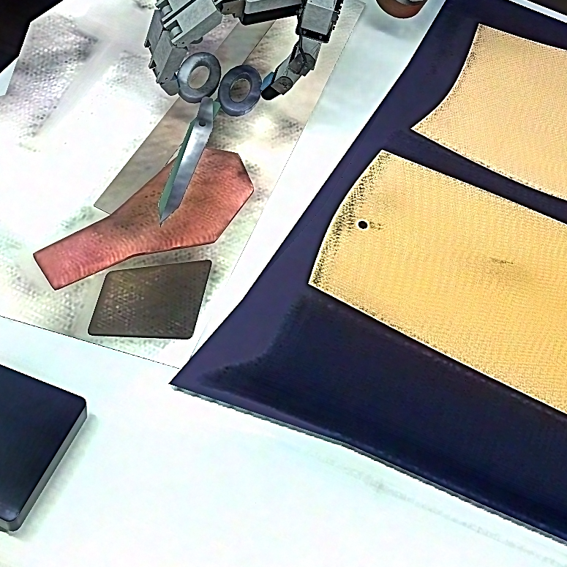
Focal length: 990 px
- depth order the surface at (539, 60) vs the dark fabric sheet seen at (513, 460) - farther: surface at (539, 60)
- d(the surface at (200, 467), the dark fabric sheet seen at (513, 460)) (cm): 33.3
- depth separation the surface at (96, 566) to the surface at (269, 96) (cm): 21.5
